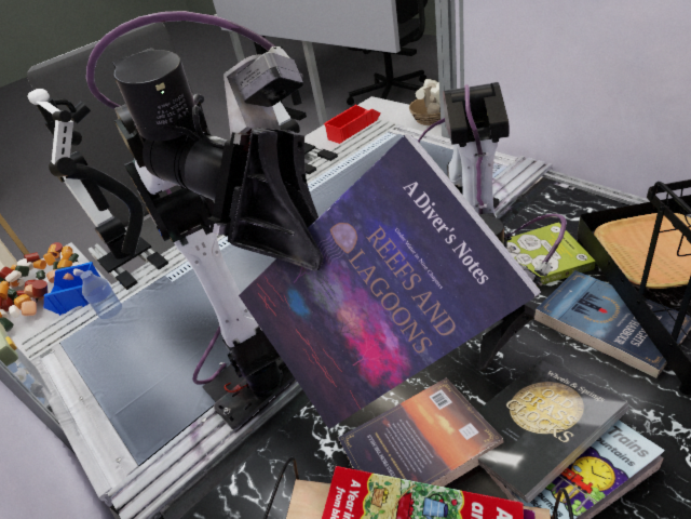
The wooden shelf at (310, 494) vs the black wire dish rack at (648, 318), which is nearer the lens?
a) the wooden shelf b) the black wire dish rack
a)
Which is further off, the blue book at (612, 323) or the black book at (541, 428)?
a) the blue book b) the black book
a)
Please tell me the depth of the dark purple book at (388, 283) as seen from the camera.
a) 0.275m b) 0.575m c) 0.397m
c)
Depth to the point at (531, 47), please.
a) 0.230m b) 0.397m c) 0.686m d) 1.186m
d)
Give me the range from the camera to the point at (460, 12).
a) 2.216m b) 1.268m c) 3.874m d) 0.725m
b)
